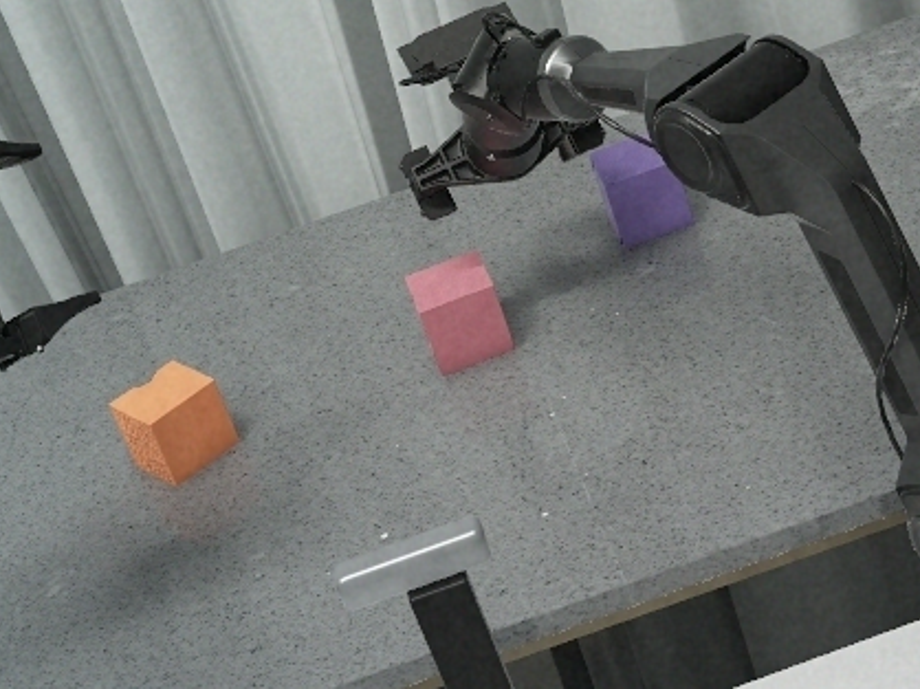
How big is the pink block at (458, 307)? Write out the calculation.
True size ~ 8.3 cm
Opposite edges: (442, 264), (479, 362)
Apparent size = sqrt((479 - 442)**2 + (362 - 264)**2) = 105 px
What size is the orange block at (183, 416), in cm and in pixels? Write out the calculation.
True size ~ 8.6 cm
Opposite edges: (131, 453), (219, 392)
Apparent size = sqrt((219 - 131)**2 + (453 - 392)**2) = 107 px
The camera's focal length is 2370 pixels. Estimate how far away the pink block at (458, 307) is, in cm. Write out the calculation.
Depth = focal length * true size / apparent size = 2370 * 8.3 / 105 = 187.3 cm
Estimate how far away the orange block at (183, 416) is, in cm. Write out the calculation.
Depth = focal length * true size / apparent size = 2370 * 8.6 / 107 = 190.5 cm
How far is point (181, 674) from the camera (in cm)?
158.6
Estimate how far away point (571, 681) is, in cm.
239.6
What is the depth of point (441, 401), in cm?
178.7
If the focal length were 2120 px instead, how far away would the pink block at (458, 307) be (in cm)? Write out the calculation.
Depth = focal length * true size / apparent size = 2120 * 8.3 / 105 = 167.6 cm
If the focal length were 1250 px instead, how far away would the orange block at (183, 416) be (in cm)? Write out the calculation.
Depth = focal length * true size / apparent size = 1250 * 8.6 / 107 = 100.5 cm
